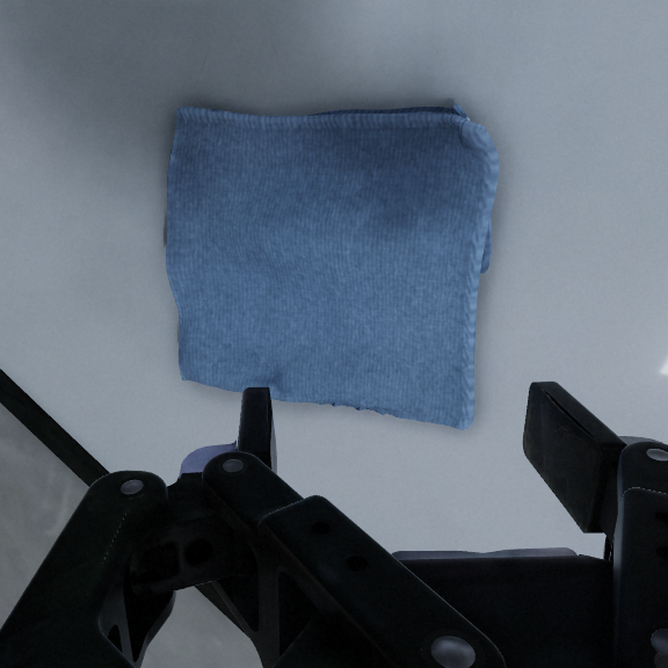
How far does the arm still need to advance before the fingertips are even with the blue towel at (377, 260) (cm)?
11 cm
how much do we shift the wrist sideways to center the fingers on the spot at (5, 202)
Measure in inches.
7 in left
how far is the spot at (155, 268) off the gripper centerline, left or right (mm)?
97 mm left
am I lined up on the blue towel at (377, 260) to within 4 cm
yes
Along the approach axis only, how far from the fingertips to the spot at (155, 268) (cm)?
17 cm
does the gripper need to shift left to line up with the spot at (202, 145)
yes
